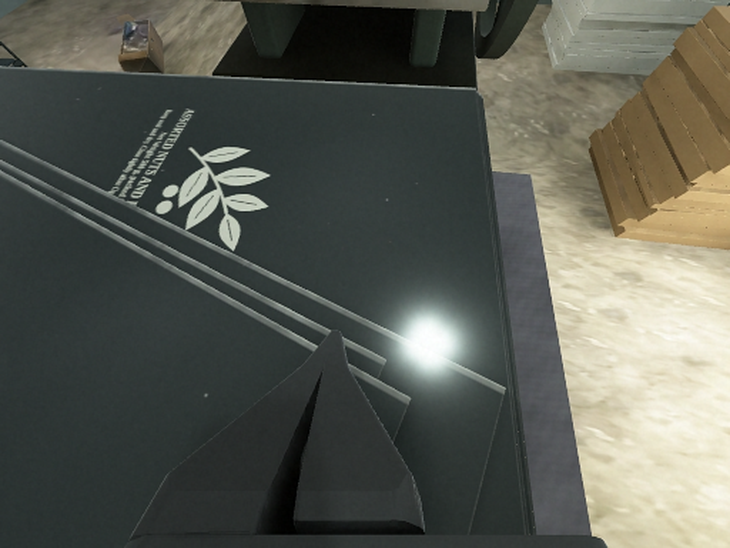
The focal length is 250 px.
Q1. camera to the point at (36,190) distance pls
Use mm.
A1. The point at (36,190) sits about 184 mm away.

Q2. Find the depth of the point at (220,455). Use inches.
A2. 1.8 in.

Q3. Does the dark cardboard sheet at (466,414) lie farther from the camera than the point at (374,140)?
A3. no

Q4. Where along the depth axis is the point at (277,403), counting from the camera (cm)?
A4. Roughly 6.1 cm.

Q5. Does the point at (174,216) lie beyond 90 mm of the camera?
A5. yes

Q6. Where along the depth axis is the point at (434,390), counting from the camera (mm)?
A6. That's 126 mm.

